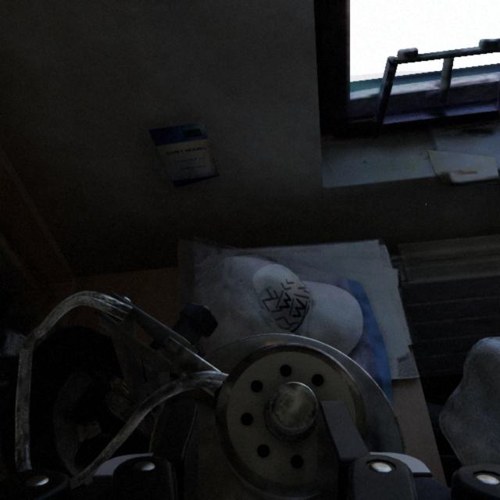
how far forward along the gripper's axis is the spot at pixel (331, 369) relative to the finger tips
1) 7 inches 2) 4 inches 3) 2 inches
3)
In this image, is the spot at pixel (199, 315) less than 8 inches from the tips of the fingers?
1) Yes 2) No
1)
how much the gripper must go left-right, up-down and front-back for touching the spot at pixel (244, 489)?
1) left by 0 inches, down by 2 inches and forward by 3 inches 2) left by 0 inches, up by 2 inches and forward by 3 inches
1)
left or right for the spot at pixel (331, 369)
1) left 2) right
2)
